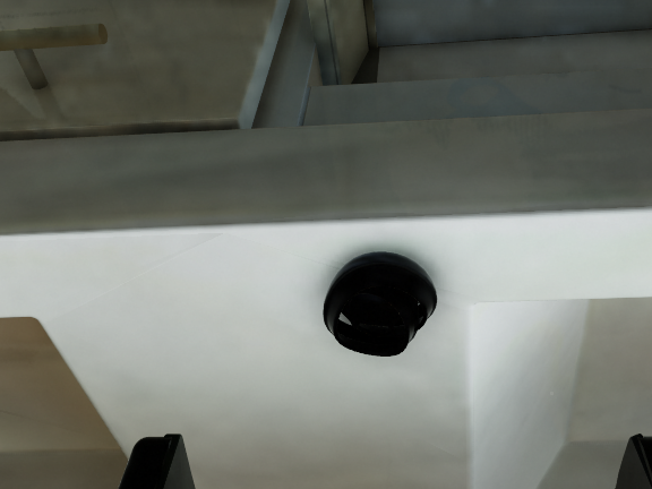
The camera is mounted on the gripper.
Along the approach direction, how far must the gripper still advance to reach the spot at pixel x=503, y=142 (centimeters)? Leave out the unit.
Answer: 18.6
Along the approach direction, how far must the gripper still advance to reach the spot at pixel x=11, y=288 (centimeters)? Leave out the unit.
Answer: 14.8
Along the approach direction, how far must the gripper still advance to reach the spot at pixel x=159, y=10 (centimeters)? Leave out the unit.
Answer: 34.2
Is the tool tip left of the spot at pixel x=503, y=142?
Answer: Yes.
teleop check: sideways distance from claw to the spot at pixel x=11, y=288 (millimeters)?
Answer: left by 167
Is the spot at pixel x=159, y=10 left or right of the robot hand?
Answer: left
